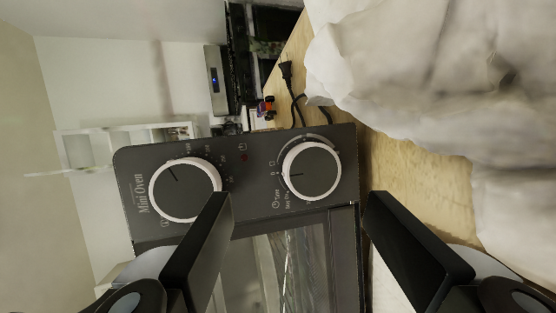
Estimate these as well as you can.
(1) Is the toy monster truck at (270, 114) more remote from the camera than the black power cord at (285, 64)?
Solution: yes
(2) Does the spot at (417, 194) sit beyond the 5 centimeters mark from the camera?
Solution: yes
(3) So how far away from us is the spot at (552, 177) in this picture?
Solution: Depth: 6.0 centimeters.
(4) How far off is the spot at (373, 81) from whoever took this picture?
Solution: About 8.5 centimeters from the camera.
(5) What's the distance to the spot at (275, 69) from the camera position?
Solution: 39.8 centimeters, roughly.
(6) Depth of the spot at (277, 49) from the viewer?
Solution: I'd estimate 126.0 centimeters.
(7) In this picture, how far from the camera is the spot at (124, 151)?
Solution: Approximately 11.2 centimeters.
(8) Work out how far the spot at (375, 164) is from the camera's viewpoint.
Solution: 14.9 centimeters, roughly.
